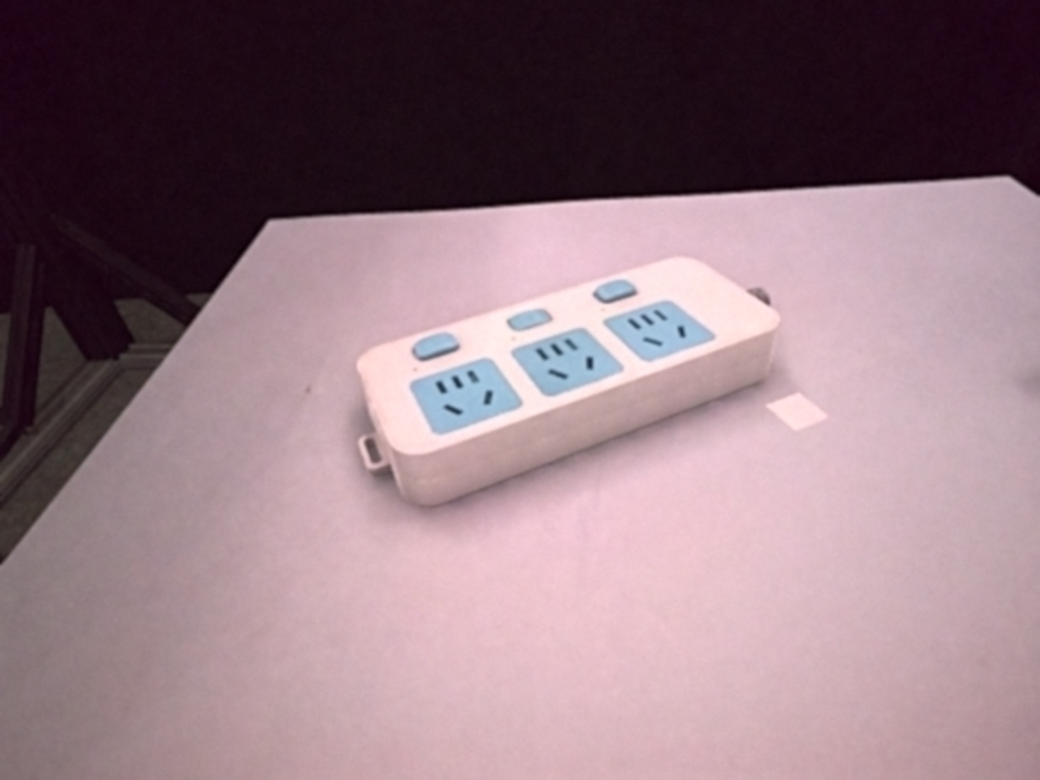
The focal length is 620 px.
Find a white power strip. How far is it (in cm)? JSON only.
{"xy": [524, 403], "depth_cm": 22.0}
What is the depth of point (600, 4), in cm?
108.7
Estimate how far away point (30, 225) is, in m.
1.211
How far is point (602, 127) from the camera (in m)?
1.217
